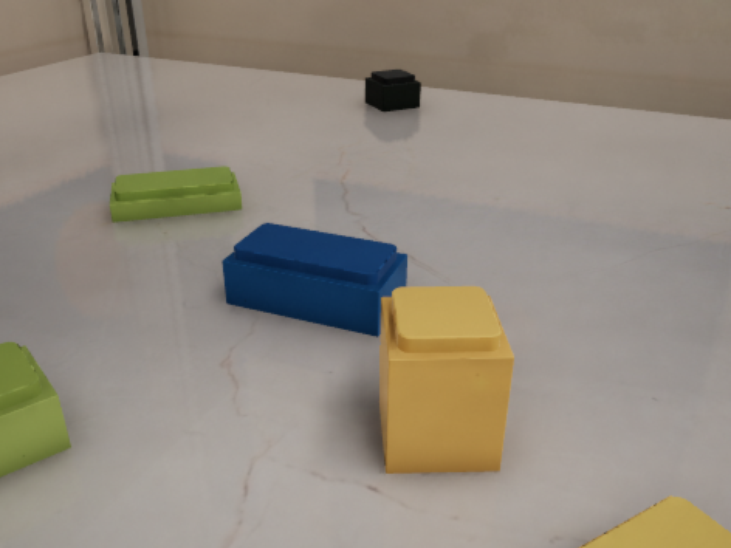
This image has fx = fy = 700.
Measure how much further back the small black toy brick located at x=392, y=90 is relative to the green toy brick located at x=126, y=191. [m]
=> 0.179
Distance from camera to the small yellow-orange toy brick located at x=457, y=420: does it exceed 0.3 metres? True or false?
=> false
Depth of the long blue toy brick located at x=358, y=284 from the viewer in m?
=> 0.250
Identify whichever of point x=601, y=539 and point x=56, y=290 lies farther from the camera.
=> point x=56, y=290
For point x=615, y=191 and point x=75, y=251, whose distance to the camera is larger?
=> point x=615, y=191
closer one? point x=155, y=138 / point x=102, y=544
=> point x=102, y=544
How far back from the lens is point x=581, y=81 in m?
=> 0.599
Quick check: how far is the green toy brick located at x=126, y=191 from the small black toy brick located at x=392, y=90 in m?
=> 0.245
